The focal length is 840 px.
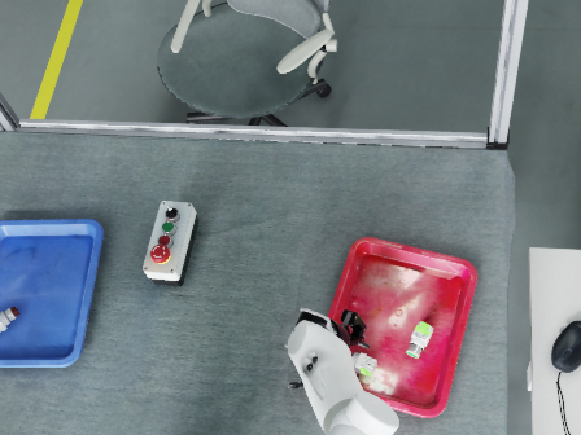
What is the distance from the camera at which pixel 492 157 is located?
1749mm

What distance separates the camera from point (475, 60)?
9.118 ft

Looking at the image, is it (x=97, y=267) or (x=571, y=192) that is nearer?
(x=97, y=267)

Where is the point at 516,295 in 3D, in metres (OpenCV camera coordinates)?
(0.645, 0.223, 2.369)

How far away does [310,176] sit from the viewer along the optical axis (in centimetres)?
178.6

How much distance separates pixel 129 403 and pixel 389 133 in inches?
30.56

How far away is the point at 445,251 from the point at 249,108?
2.697ft

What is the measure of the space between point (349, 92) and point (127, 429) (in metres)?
1.534

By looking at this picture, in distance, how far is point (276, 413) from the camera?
5.101ft

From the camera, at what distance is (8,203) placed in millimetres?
1854

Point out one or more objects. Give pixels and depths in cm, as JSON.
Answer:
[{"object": "control box", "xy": [177, 215], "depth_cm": 168.9}, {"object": "blue tray", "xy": [31, 280], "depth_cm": 175.1}, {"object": "chair", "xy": [278, 12], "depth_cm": 218.5}, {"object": "black computer mouse", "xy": [564, 346], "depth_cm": 163.4}]

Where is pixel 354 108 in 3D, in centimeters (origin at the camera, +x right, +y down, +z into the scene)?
(21.2, -36.3, 275.0)

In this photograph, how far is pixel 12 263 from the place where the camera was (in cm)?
177.6

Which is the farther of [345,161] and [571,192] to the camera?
[571,192]

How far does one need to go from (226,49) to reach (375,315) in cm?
106.8

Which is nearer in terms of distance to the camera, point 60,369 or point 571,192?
point 60,369

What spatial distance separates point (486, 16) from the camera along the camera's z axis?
2862 millimetres

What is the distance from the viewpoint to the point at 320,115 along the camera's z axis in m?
2.753
